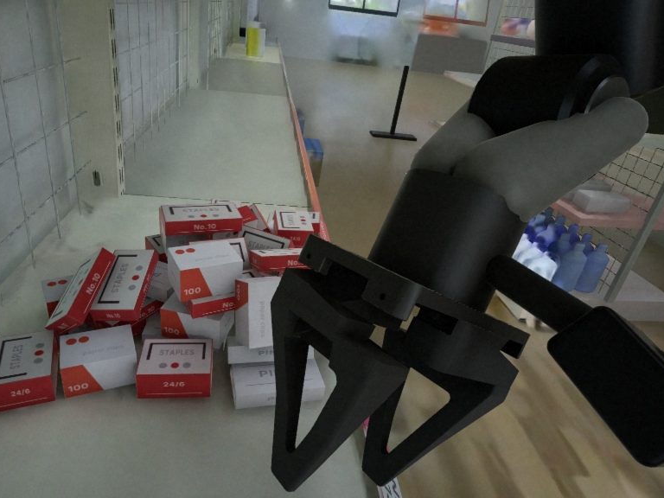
Of the surface at [318, 349] and the surface at [231, 312], the camera is farther from the surface at [231, 312].
distance from the surface at [231, 312] to the surface at [318, 349] is roughly 8 inches
Depth-wise, of the surface at [432, 318] and the surface at [92, 287], the nearer is the surface at [432, 318].
The surface at [92, 290] has a depth from the camera of 14 inches.
The surface at [92, 287] and the surface at [622, 322] sit about 14 inches from each other.
Of the surface at [214, 137] and the surface at [622, 322], the one nearer the lens is the surface at [622, 322].
In the real scene, the surface at [92, 290] and the surface at [432, 318] are separated by 11 inches, point to point.
